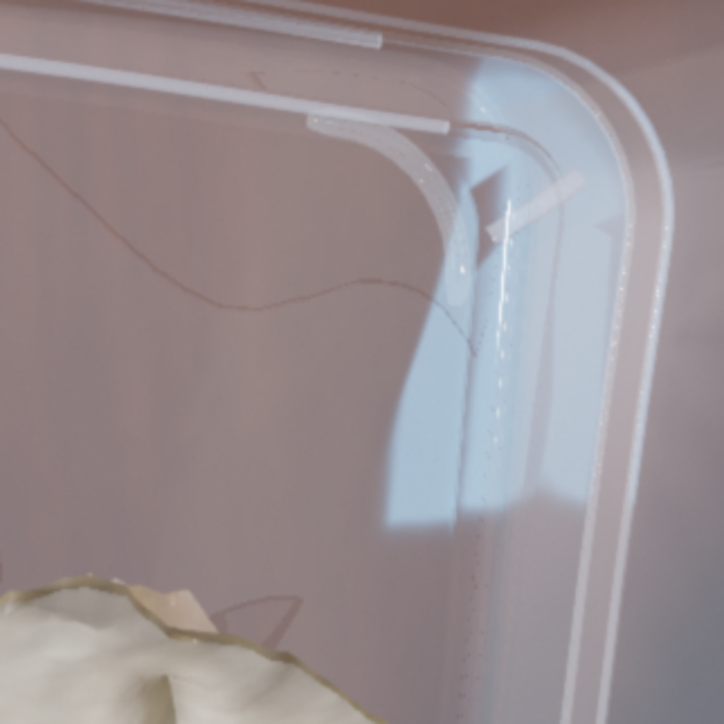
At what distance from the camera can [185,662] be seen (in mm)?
49

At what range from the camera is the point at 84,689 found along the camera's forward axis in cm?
4.9

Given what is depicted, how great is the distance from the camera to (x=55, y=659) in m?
0.048

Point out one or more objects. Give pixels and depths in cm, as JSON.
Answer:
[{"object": "clear plastic container", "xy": [306, 311], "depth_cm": 19.5}]

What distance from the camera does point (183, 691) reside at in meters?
0.054

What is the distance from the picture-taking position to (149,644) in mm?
47

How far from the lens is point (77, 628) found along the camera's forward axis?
4.7cm

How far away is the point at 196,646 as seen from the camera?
4.8cm
